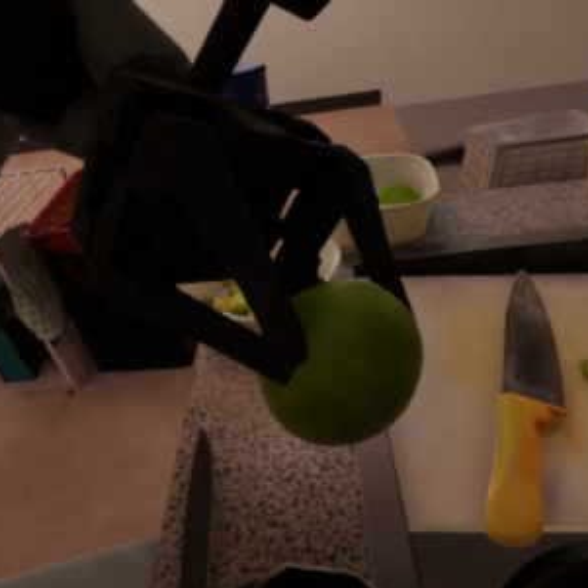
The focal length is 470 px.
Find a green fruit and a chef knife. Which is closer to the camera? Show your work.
Green fruit: at (358, 381), depth ≈ 12.7 cm
Chef knife: at (518, 481), depth ≈ 27.9 cm
Comparison: 12.7 < 27.9
Closer to the camera: green fruit
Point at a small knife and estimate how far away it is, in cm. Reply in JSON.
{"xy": [200, 483], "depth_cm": 30.2}
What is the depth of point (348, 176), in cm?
18.4
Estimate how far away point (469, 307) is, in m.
0.43
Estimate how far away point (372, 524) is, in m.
0.28
